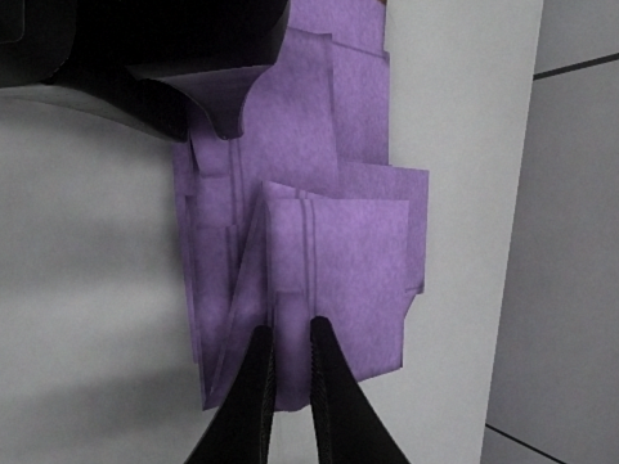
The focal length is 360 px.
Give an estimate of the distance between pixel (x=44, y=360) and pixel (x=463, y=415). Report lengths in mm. I get 368 mm.
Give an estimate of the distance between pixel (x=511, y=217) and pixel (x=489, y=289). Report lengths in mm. I get 80 mm.
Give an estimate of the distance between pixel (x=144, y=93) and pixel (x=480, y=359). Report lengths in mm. I get 393 mm.
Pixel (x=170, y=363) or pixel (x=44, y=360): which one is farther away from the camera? Pixel (x=170, y=363) is the more distant one.
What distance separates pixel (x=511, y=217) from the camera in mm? 389 mm.
